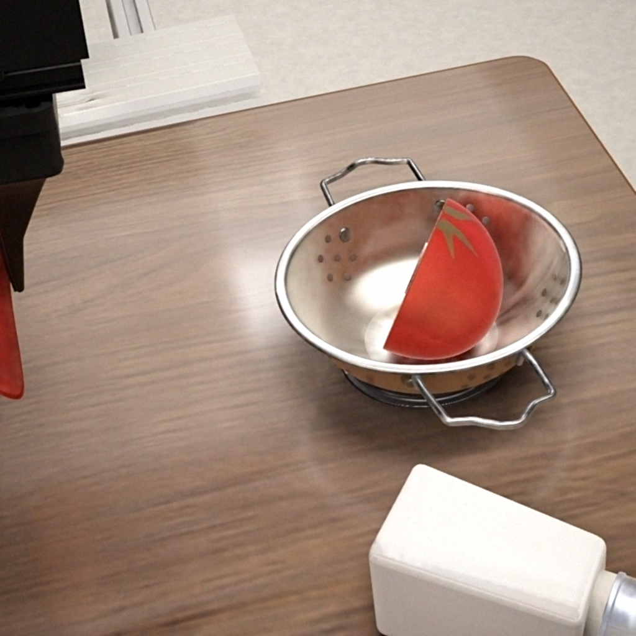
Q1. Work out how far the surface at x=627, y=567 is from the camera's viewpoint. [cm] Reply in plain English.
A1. I'd say 40.0 cm.

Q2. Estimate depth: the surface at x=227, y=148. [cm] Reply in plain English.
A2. Its depth is about 58.7 cm.

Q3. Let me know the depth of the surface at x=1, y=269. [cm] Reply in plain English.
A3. Somewhere near 43.0 cm.

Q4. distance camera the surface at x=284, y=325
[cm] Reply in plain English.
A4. Estimated at 49.6 cm.

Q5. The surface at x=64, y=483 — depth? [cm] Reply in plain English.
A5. 44.8 cm.

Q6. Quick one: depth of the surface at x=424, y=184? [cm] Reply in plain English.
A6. Looks like 49.1 cm.

